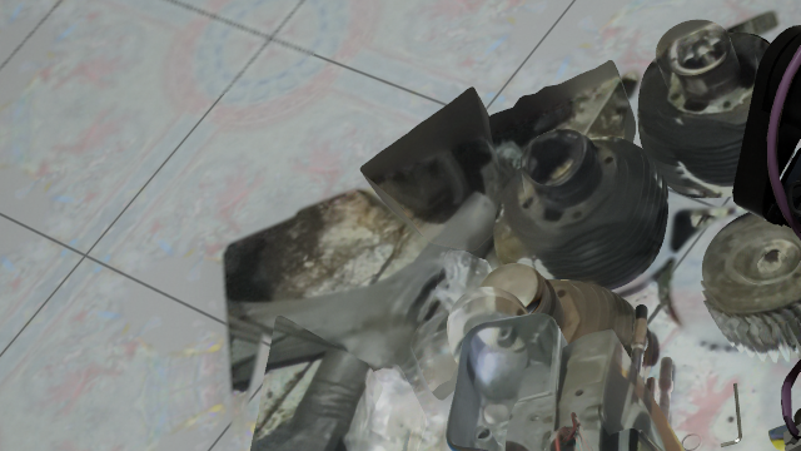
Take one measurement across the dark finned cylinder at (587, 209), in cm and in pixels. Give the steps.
Actual size ~ 14.9 cm
Opposite edges: (502, 194), (666, 223)
Size in pixels = sqrt((666 - 502)**2 + (223 - 194)**2) = 167 px
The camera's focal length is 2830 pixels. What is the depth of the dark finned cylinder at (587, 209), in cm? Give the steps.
Distance from the camera = focal length * actual size / size in pixels = 2830 * 14.9 / 167 = 252.5 cm
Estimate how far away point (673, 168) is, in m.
2.457
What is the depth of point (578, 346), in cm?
205.3
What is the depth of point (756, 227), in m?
2.346
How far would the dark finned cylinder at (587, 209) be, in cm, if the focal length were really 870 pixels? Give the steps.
Distance from the camera = focal length * actual size / size in pixels = 870 * 14.9 / 167 = 77.6 cm
